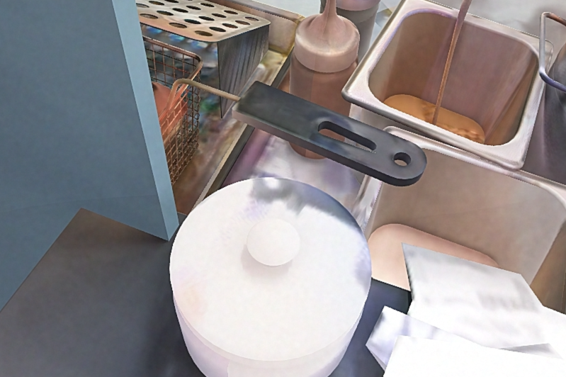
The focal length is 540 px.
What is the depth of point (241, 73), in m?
0.63
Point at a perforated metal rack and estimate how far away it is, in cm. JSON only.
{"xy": [249, 42], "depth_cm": 61.8}
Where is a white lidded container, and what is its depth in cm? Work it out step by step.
Location: (311, 268)
Edges: (174, 303), (371, 272)
Size in pixels = √((371 − 174)² + (303 − 272)²) = 199 px
Real size ≈ 8.4 cm
Distance from the camera = focal length × real size / size in pixels = 540 × 8.4 / 199 = 22.8 cm
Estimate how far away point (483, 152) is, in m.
0.44
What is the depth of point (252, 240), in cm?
22.0
